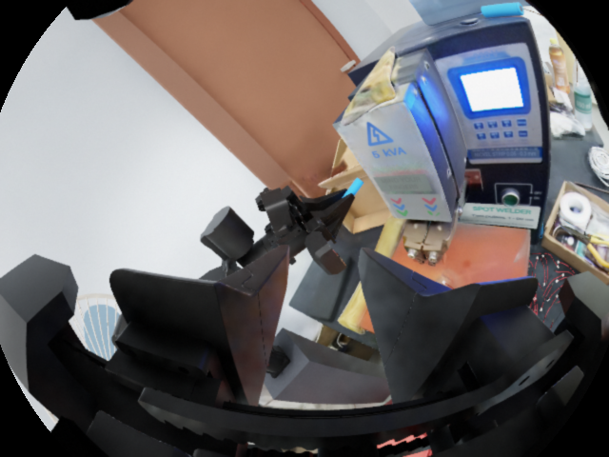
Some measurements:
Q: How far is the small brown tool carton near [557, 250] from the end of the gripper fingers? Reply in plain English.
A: Around 42.9 cm, I'd say.
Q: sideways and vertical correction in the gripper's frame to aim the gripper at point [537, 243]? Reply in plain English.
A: The sideways and vertical offset from the gripper's axis to point [537, 243] is 39.8 cm right and 5.9 cm down.
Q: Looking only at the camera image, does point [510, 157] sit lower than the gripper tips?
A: No.
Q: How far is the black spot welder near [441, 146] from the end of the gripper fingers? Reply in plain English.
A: Around 14.9 cm, I'd say.
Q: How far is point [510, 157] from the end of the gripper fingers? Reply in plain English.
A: Around 28.0 cm, I'd say.
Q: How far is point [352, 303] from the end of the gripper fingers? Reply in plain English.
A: Around 26.4 cm, I'd say.
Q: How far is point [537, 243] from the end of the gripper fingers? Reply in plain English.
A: Around 42.1 cm, I'd say.
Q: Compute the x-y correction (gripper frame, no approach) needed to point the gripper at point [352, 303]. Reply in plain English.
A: It's 6.5 cm right and 18.3 cm down in the gripper's frame.
